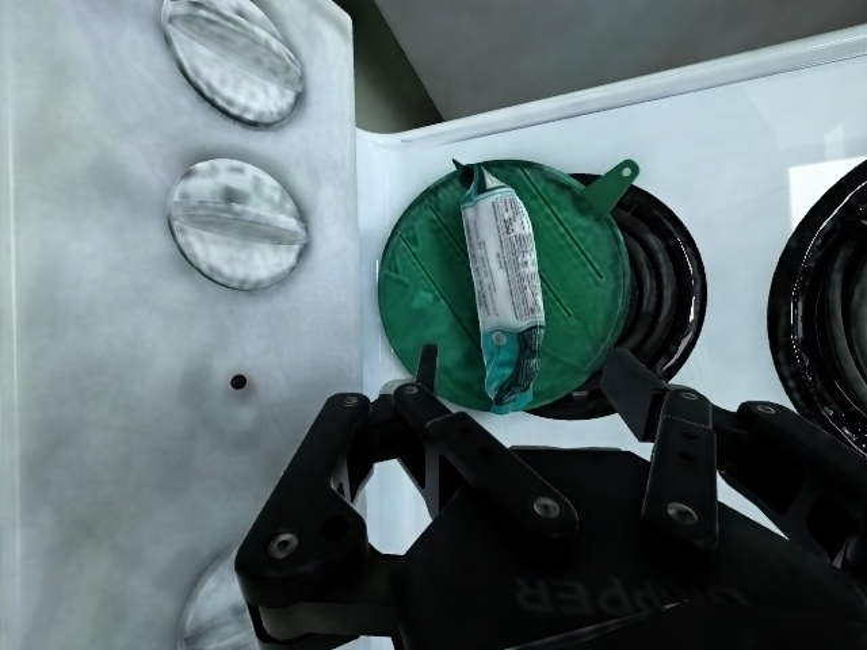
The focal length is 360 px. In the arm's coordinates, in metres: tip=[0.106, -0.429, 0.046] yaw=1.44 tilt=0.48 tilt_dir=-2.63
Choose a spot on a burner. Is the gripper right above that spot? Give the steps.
Burner: at (856, 336)
Spot straight below the gripper: (527, 349)
Error right in the picture ≈ 0.190 m
Error up in the picture ≈ 0.011 m
Picture right, in the arm's axes = (cos(yaw), sin(yaw)) = (cos(1.44), sin(1.44)) = (0.130, 0.991)
Picture up, in the arm's axes = (-sin(yaw), cos(yaw)) = (-0.991, 0.130)
Move = error right × picture right + error up × picture up = 0.190 × (0.130, 0.991) + 0.011 × (-0.991, 0.130) = (0.014, 0.190) m
Target = tip + move = (0.106, -0.429) + (0.014, 0.190) = (0.120, -0.239) m
Distance to move = √(0.014² + 0.190²) = 0.191 m
Lined up (within 0.02 m)? 0.191 ≥ 0.02, so no
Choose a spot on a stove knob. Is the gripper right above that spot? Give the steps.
Stove knob: at (218, 44)
Spot straight below the gripper: (527, 349)
Error right in the picture ≈ -0.106 m
Error up in the picture ≈ 0.120 m
Picture right, in the arm's axes = (cos(yaw), sin(yaw)) = (cos(1.44), sin(1.44)) = (0.130, 0.991)
Picture up, in the arm's axes = (-sin(yaw), cos(yaw)) = (-0.991, 0.130)
Move = error right × picture right + error up × picture up = -0.106 × (0.130, 0.991) + 0.120 × (-0.991, 0.130) = (-0.133, -0.089) m
Target = tip + move = (0.106, -0.429) + (-0.133, -0.089) = (-0.027, -0.518) m
Distance to move = √((-0.133)² + (-0.089)²) = 0.160 m
Lined up (within 0.02 m)? 0.160 ≥ 0.02, so no
